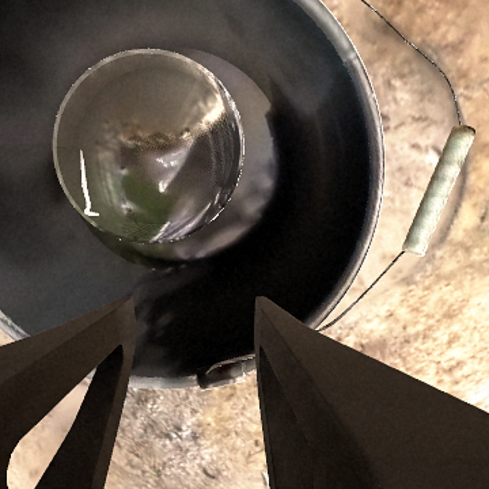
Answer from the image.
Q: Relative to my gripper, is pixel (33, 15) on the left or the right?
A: Left
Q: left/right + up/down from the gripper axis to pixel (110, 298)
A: Left 0.097 meters, then down 0.126 meters
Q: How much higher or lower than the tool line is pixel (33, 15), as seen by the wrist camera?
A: Up 0.099 meters
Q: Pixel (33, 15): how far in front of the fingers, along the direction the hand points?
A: 0.178 meters
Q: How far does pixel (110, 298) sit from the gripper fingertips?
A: 0.260 meters
